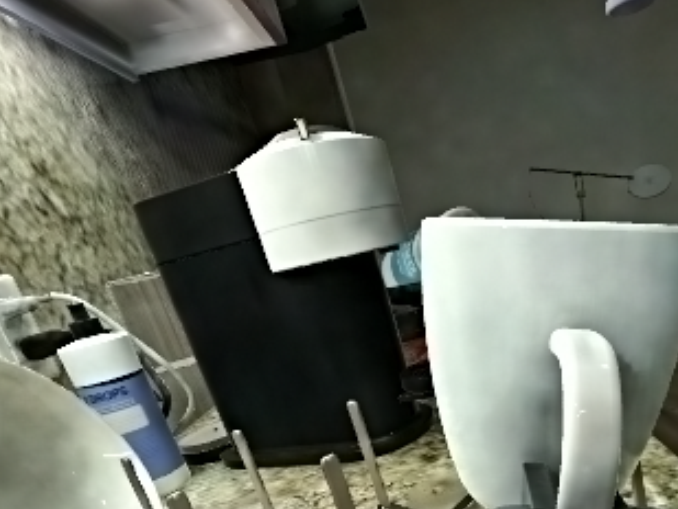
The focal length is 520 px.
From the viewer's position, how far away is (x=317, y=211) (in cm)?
49.4

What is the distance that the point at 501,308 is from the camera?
0.142 metres

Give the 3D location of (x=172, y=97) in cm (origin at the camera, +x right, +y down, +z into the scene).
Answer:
(-28.7, -28.7, 136.3)

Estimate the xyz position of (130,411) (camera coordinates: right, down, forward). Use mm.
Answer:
(-195, 171, 590)

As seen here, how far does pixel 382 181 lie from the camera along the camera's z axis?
517 millimetres

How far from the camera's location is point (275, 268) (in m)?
0.531

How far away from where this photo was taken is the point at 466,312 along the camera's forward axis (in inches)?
5.95

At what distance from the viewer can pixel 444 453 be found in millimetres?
461

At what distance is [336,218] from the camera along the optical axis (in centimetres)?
49.3

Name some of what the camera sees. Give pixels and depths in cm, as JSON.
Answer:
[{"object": "coffee machine", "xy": [222, 255], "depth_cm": 57.4}, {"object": "white mug", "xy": [602, 299], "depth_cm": 13.0}]

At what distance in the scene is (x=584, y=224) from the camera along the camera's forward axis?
0.430 feet

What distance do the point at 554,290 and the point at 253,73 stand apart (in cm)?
192.1
